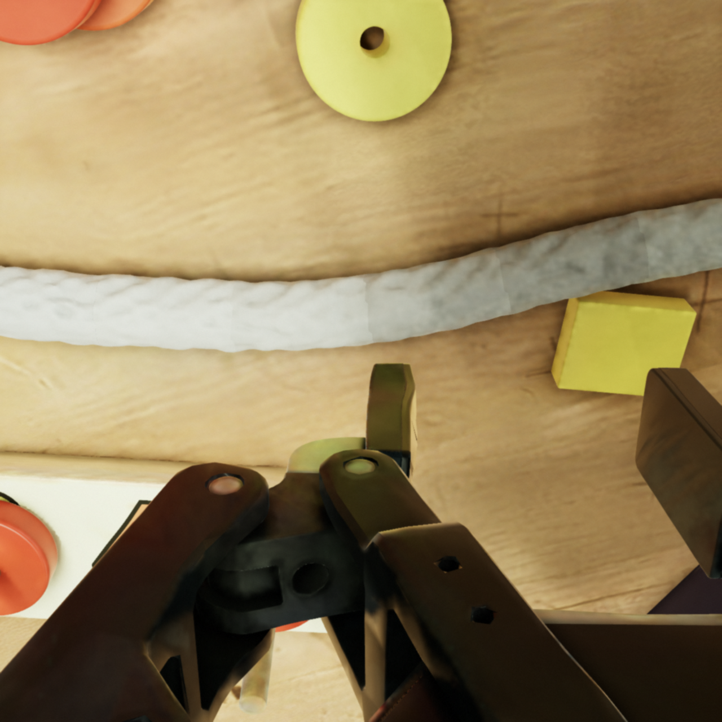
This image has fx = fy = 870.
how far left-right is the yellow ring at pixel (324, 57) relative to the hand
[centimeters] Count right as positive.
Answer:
-4.1
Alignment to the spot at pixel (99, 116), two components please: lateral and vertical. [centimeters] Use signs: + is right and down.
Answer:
(-9.8, -4.3)
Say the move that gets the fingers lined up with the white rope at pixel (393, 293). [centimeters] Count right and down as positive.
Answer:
(-2.4, -0.1)
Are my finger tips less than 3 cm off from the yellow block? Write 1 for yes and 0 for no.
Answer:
0
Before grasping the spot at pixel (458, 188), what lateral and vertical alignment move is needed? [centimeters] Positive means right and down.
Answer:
(-0.7, -2.5)
